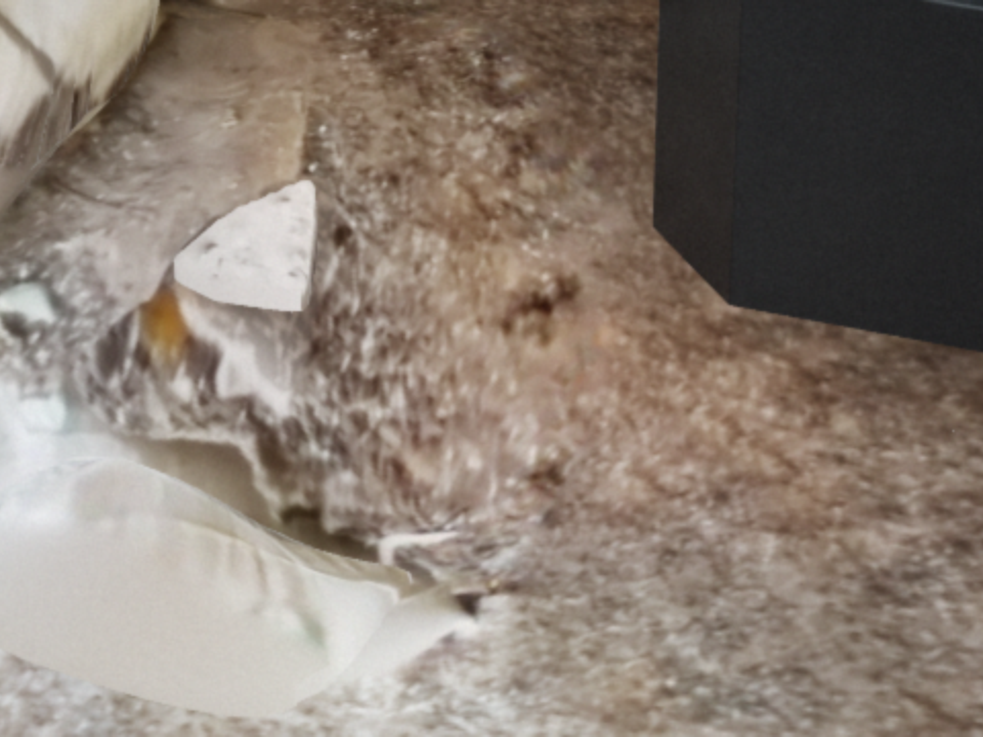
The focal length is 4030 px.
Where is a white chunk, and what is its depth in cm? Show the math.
Location: (246, 246)
Edges: (186, 245), (317, 245)
Apparent size = 317 - 186 = 131 px
Actual size ≈ 7.4 cm
Depth = focal length × actual size / apparent size = 4030 × 7.4 / 131 = 227.6 cm
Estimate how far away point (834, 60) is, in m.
2.071
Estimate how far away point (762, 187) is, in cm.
212.8
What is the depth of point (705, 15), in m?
2.112
